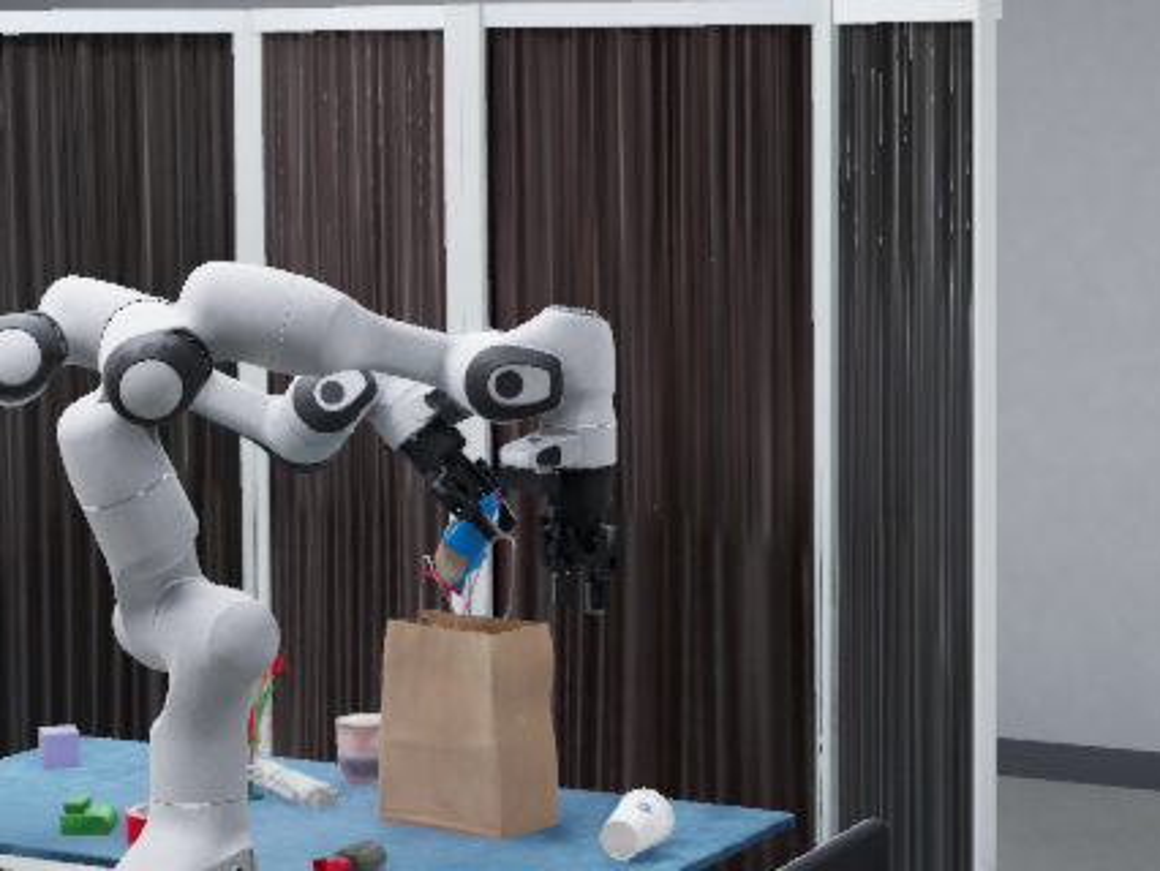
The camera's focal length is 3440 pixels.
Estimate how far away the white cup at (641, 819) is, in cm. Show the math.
True span ≈ 9.9 cm
Opposite edges: (599, 840), (667, 807)
Span in pixels = √((667 - 599)² + (840 - 807)²) = 76 px
Distance from the camera = focal length · true span / span in pixels = 3440 · 9.9 / 76 = 448.1 cm
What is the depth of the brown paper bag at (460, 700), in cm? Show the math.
True span ≈ 22.5 cm
Opposite edges: (381, 698), (550, 704)
Span in pixels = √((550 - 381)² + (704 - 698)²) = 169 px
Distance from the camera = focal length · true span / span in pixels = 3440 · 22.5 / 169 = 458.0 cm
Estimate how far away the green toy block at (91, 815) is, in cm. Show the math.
True span ≈ 7.3 cm
Opposite edges: (59, 815), (117, 815)
Span in pixels = 117 - 59 = 58 px
Distance from the camera = focal length · true span / span in pixels = 3440 · 7.3 / 58 = 433.0 cm
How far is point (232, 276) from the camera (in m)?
3.767
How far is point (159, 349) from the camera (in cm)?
370.9
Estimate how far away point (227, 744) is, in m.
3.894
